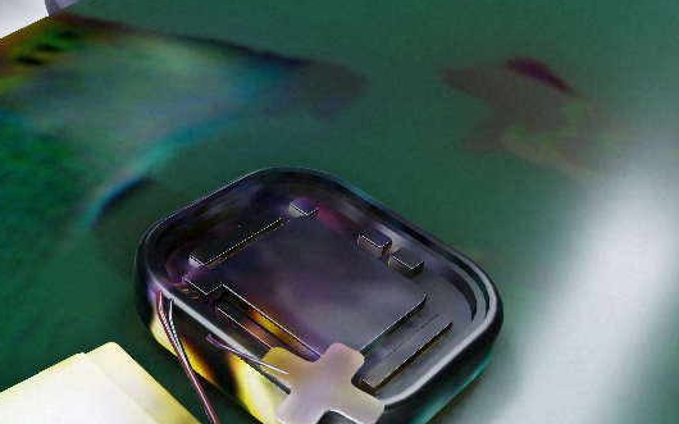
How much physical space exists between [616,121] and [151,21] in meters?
0.097

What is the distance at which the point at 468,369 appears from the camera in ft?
0.466

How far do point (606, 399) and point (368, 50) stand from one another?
0.098 m

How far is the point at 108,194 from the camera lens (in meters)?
0.169

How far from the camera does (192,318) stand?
136 millimetres

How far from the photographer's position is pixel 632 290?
176mm

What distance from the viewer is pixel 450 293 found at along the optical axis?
0.154 m

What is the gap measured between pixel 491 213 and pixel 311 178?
0.037 metres

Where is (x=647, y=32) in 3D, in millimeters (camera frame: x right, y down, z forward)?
(74, -43, 258)

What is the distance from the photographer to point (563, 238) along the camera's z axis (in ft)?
0.603

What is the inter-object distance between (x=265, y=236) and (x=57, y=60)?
69 mm

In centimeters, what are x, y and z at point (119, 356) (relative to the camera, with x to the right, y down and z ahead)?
(-2.8, 1.8, 13.5)

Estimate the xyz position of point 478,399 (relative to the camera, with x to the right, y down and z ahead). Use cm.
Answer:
(1.9, 2.6, 14.9)

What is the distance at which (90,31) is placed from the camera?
0.684 feet

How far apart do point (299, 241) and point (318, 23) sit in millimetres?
88

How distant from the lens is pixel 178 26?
217 mm

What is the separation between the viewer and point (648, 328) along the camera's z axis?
16.9cm
